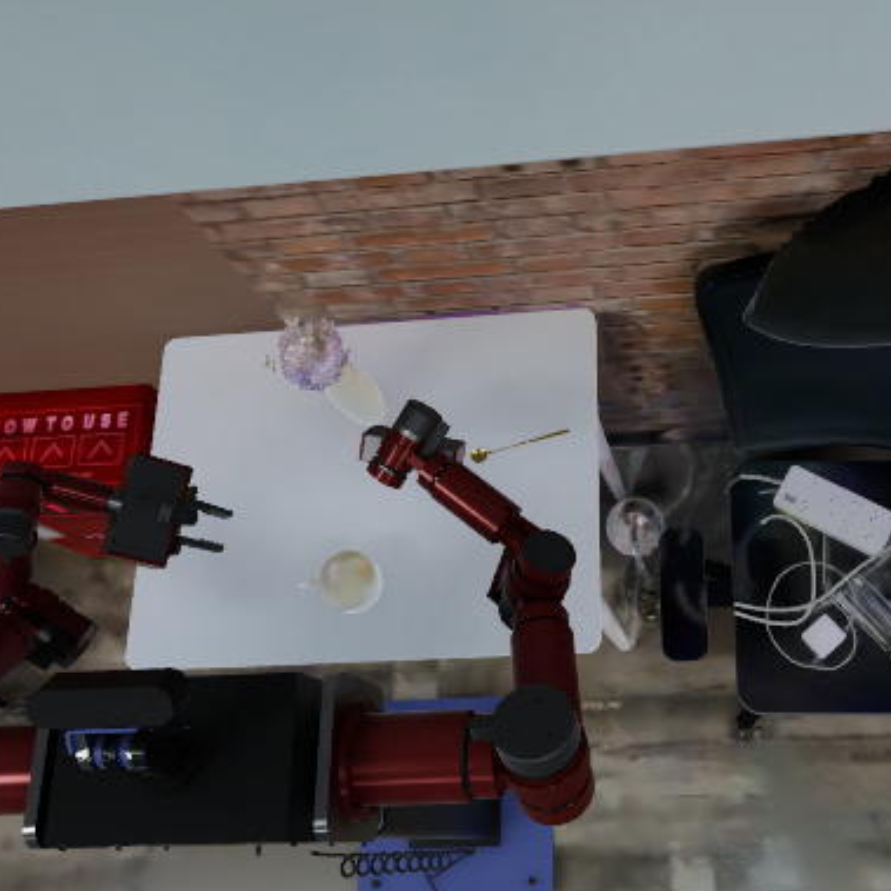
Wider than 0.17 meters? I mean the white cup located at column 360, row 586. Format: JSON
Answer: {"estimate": false}
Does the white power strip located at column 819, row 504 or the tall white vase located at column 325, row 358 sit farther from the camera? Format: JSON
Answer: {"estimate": "white power strip"}
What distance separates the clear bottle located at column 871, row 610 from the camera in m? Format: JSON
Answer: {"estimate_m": 2.10}
